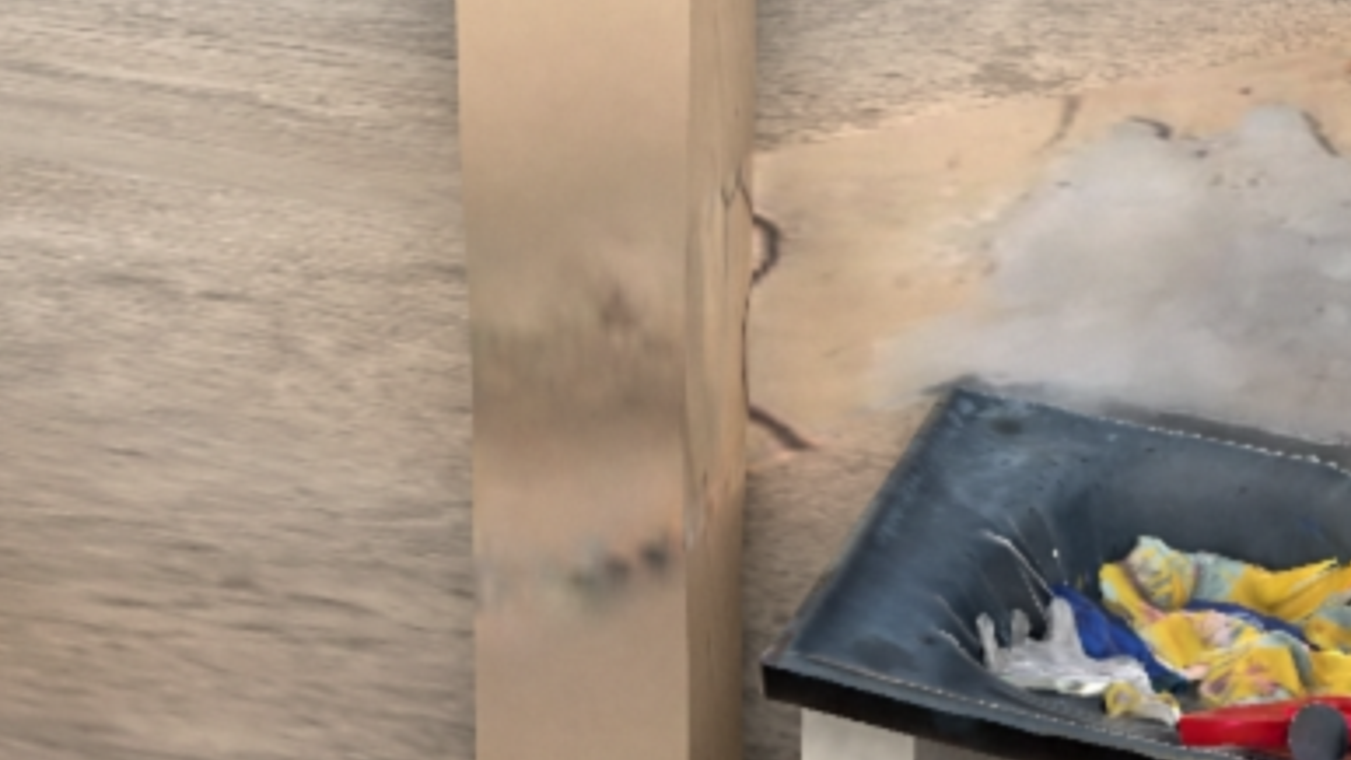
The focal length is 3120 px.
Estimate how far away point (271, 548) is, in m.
3.193
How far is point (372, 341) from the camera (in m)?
3.058
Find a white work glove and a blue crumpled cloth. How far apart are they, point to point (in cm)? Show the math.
White work glove: pixel (1023, 656), depth ≈ 258.4 cm
Blue crumpled cloth: pixel (1107, 628), depth ≈ 267.2 cm
Difference in the image plane ≈ 7.5 cm
Depth difference = 267.2 - 258.4 = 8.8 cm
Distance = √(difference in the image plane² + depth difference²) = √(7.5² + 8.8²) = 11.6 cm
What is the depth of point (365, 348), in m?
3.064
